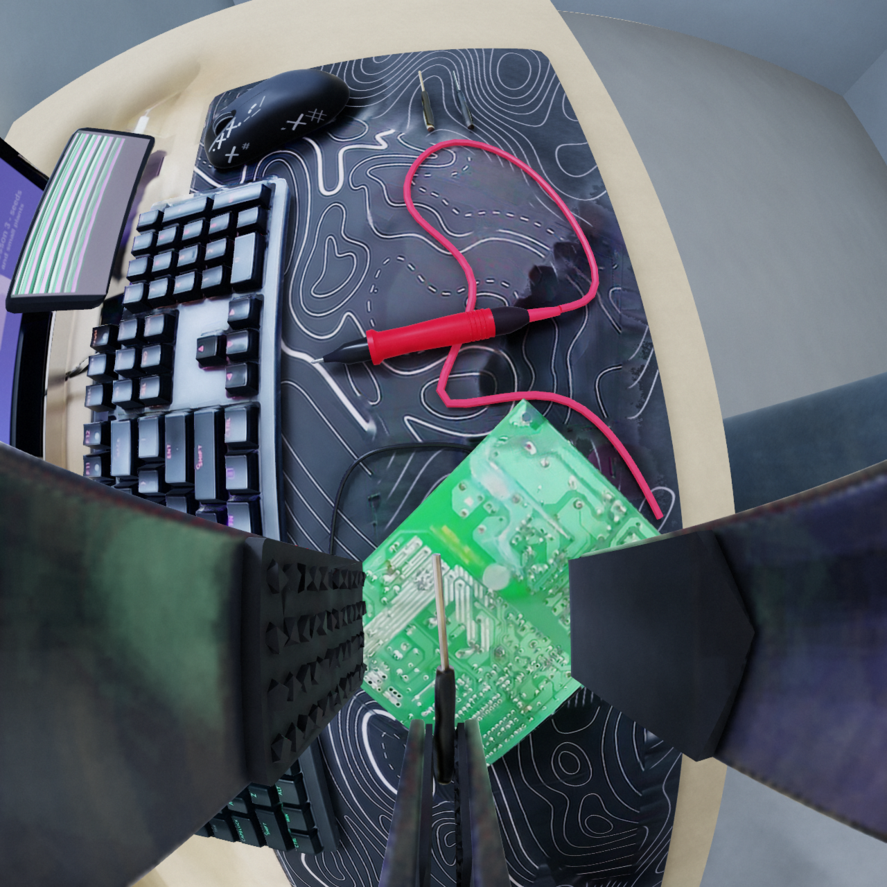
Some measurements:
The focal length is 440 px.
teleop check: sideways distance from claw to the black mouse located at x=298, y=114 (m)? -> I need to move sideways to line up with the black mouse located at x=298, y=114, and the move is 0.102 meters left.
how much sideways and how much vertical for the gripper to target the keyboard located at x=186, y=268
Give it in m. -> Aligning the claw with the keyboard located at x=186, y=268 in the gripper's frame takes 0.154 meters left and 0.189 meters up.
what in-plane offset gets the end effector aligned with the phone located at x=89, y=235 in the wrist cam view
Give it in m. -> Getting the TCP in line with the phone located at x=89, y=235 takes 0.230 meters left and 0.221 meters up.
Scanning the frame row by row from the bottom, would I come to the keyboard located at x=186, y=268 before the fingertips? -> No.
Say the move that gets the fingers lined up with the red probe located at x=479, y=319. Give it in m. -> Lining the jaws up with the red probe located at x=479, y=319 requires a translation of 0.018 meters right and 0.149 meters up.
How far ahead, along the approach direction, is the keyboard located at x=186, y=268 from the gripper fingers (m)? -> In the gripper's forward direction, the gap from the tips to the keyboard located at x=186, y=268 measures 0.120 meters.
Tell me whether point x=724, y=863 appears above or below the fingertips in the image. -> Point x=724, y=863 appears below the fingertips in the image.
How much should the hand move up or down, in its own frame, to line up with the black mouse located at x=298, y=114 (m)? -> In the gripper frame, the black mouse located at x=298, y=114's up/down displacement from the approach line is 0.312 meters up.
